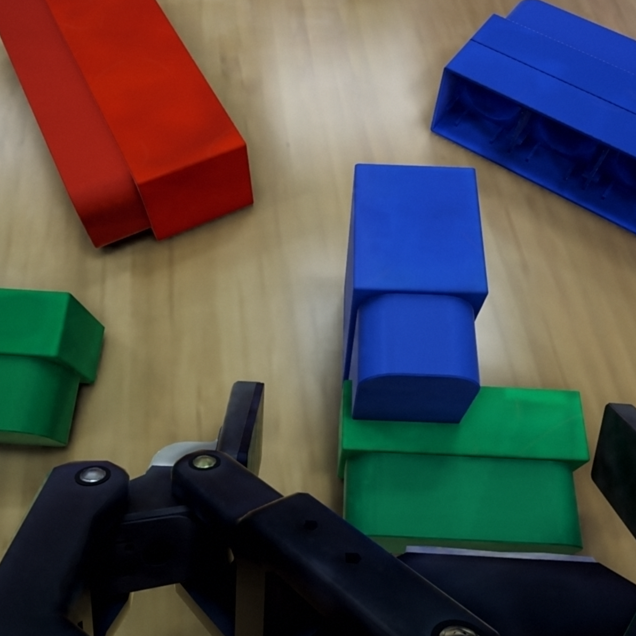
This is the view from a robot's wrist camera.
Which of these two is further from the camera: point (371, 304), the red toy brick at (129, 144)? -> red toy brick at (129, 144)
point (2, 224) or the blue toy brick at (422, 218) nearer to camera -> blue toy brick at (422, 218)
Calculate the distance from the red toy brick at (129, 144) to the blue toy brick at (422, 218). Answer in centimeters. Just the number. -> 10.7
How far do you reckon point (371, 304) is from point (201, 430)? Answer in centimeters. Just the number. -> 7.7
Looking at this photo, what's the depth of point (78, 94)? Answer in centimeters. Just the number. -> 21.9
point (201, 430) further than 9 cm from cam -> Yes.
